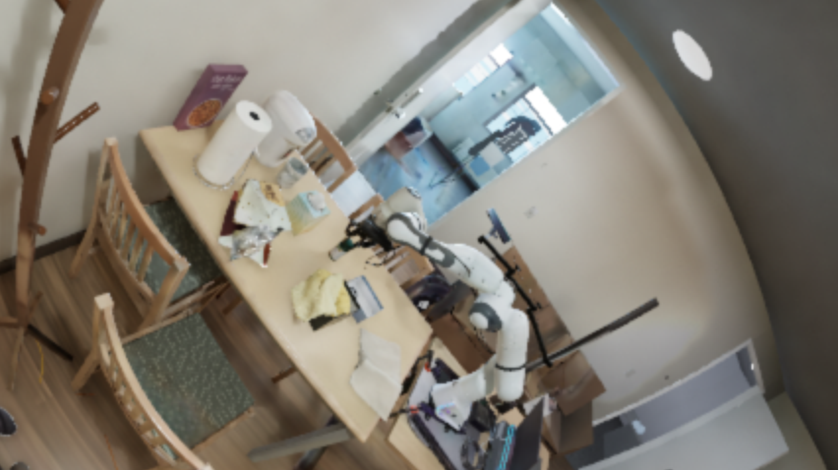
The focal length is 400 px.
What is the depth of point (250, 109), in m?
1.217
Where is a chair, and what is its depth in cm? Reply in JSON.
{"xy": [335, 150], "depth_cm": 195.1}
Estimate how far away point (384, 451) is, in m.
2.164
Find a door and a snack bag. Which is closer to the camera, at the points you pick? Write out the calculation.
Door: at (465, 46), depth ~ 226.2 cm
Snack bag: at (264, 211), depth ~ 126.0 cm
Depths: 126.0 < 226.2
Closer: snack bag
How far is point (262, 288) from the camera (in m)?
1.237
